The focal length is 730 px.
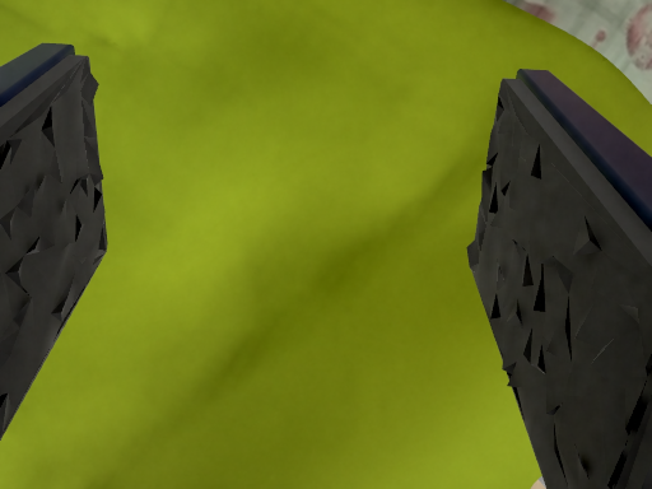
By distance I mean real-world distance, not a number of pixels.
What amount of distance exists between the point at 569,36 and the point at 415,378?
0.154m

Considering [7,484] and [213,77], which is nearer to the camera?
[213,77]

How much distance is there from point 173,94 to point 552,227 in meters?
0.219

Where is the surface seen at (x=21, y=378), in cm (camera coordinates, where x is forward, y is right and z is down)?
(6.7, -2.8, 1.2)

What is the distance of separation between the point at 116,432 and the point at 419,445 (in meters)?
0.136

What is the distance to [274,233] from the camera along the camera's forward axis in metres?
0.306

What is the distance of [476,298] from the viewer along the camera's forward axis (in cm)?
30.9

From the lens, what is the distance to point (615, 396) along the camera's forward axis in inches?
1.91

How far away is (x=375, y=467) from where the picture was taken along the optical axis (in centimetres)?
32.9

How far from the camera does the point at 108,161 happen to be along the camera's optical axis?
264 millimetres

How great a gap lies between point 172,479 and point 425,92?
20.9cm

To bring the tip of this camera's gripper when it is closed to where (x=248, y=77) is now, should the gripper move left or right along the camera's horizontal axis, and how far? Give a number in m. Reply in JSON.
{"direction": "left", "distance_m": 0.024}

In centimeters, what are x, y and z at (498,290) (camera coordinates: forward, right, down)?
(7.9, 1.9, 0.5)

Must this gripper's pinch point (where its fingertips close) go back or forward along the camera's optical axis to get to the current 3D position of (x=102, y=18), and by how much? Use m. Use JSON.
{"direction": "forward", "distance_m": 0.142}

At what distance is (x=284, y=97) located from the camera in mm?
269

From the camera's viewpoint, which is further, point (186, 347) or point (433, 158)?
point (186, 347)

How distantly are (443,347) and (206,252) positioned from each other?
0.355 feet

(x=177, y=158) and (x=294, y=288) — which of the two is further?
(x=294, y=288)

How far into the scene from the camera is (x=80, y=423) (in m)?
0.320

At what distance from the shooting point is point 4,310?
0.063 m

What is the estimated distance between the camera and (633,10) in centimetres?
24.6

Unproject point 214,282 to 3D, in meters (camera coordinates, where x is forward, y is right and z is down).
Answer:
(0.311, -0.047, 0.016)

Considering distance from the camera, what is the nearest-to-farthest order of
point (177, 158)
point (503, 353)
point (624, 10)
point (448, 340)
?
point (503, 353) → point (624, 10) → point (177, 158) → point (448, 340)

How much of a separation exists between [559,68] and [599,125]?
0.198 m

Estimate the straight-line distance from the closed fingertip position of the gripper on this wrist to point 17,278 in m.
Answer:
0.037

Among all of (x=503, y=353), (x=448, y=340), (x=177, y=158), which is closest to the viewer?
(x=503, y=353)

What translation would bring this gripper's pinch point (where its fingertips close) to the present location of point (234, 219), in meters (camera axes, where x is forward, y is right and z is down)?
(0.204, -0.033, 0.000)
